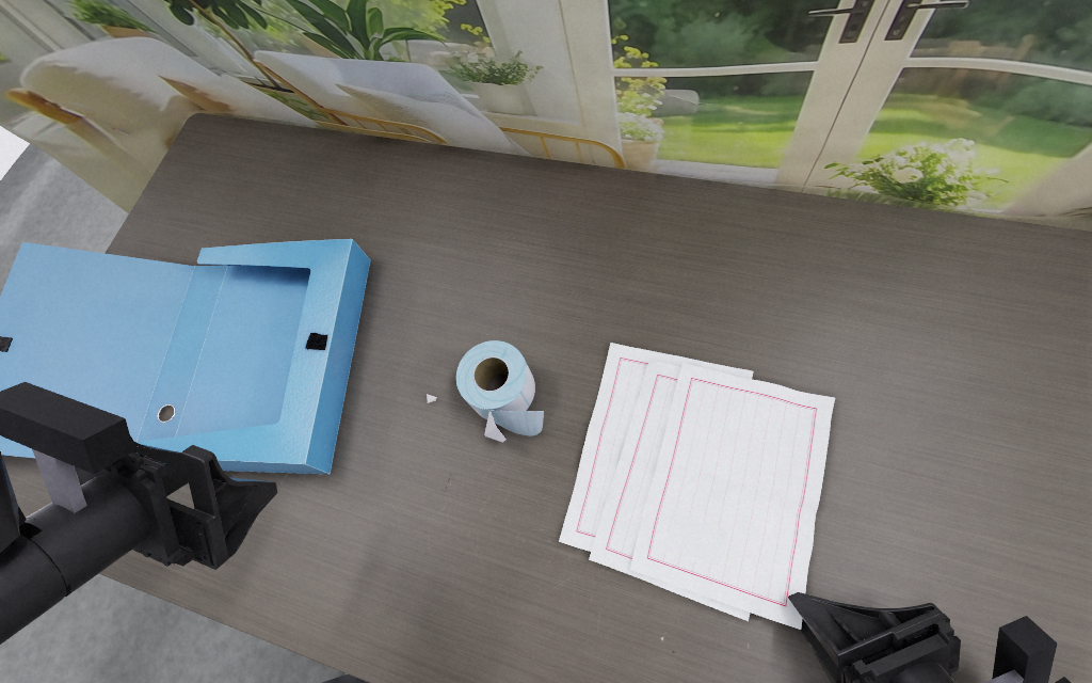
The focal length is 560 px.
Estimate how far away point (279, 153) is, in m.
0.95
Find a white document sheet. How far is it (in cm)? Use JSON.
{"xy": [716, 506], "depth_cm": 62.4}
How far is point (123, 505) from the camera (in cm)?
38.4
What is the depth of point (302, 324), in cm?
73.8
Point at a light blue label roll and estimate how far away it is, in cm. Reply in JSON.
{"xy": [477, 366], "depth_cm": 67.7}
